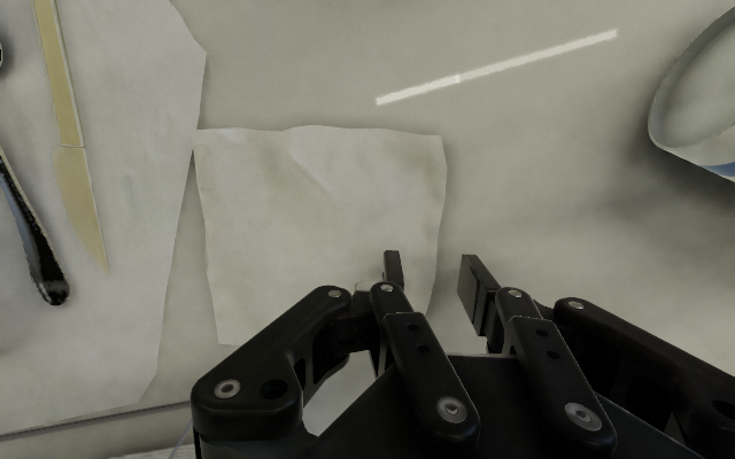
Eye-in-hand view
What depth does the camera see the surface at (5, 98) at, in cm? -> I'd say 16.0cm.
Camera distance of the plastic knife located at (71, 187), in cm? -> Roughly 17.1cm.
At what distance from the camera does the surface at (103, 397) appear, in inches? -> Roughly 8.4in from the viewpoint.
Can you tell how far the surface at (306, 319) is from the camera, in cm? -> Its depth is about 10.0cm.
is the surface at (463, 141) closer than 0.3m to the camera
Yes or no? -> yes
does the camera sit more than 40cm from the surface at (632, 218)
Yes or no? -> no
